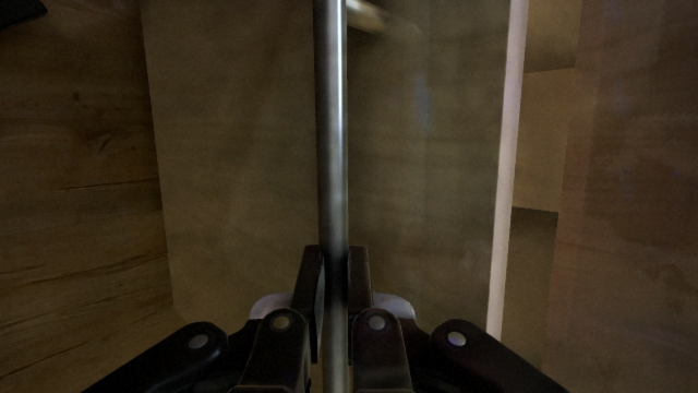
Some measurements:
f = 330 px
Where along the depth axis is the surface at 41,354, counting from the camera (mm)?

The distance between the lens and the surface at 41,354 is 555 millimeters.

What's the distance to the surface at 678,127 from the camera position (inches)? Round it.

The range from the camera to the surface at 678,127 is 6 inches.

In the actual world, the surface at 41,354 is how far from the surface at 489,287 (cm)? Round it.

The 3D distance between the surface at 41,354 and the surface at 489,287 comes to 75 centimeters.

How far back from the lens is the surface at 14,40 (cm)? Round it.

From the viewpoint of this photo, the surface at 14,40 is 49 centimeters away.

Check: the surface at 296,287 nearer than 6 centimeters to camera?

nope

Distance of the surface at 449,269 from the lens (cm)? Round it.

From the viewpoint of this photo, the surface at 449,269 is 12 centimeters away.

